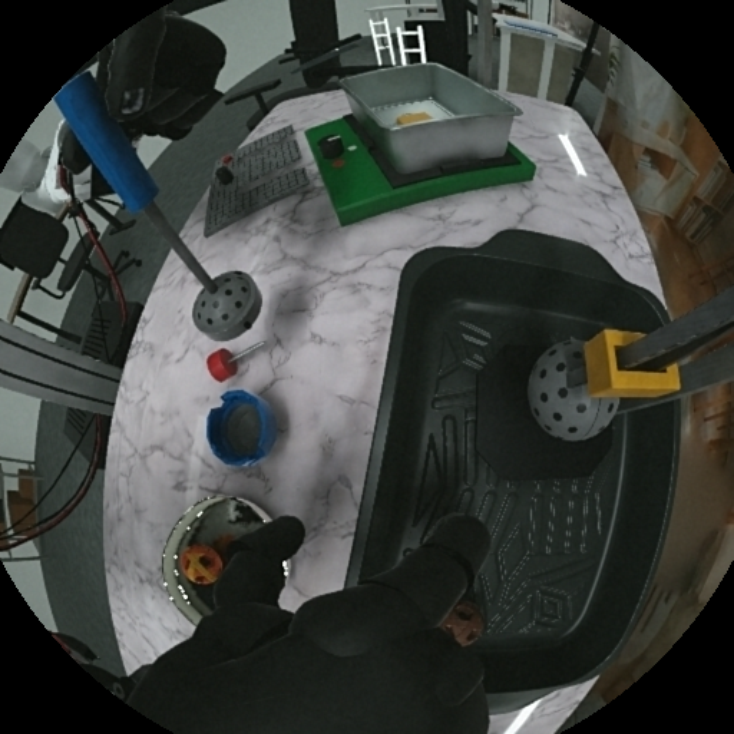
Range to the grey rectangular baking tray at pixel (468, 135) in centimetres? 21.3 cm
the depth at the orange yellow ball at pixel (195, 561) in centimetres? 18.4 cm
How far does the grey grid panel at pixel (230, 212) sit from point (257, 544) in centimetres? 40.8 cm
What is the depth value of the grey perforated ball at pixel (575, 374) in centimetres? 9.7 cm
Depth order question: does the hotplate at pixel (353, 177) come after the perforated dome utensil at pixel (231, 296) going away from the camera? Yes
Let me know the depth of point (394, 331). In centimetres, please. 18.7 cm
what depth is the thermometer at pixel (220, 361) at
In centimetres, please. 24.2 cm
